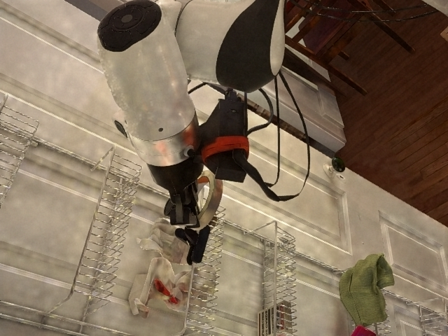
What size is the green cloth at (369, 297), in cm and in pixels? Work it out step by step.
True size: about 14.6 cm
Edge pixels: (358, 260), (377, 322)
Size in the image = sqrt((377 - 358)^2 + (322 - 260)^2) = 65 px
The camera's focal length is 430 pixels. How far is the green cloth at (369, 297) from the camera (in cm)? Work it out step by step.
Distance from the camera = focal length * true size / size in the image = 430 * 14.6 / 65 = 96.6 cm
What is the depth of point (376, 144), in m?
2.413
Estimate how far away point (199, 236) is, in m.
0.784
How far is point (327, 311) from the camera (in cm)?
108.2
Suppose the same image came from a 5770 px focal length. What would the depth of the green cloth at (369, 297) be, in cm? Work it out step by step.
Distance from the camera = focal length * true size / size in the image = 5770 * 14.6 / 65 = 1296.0 cm
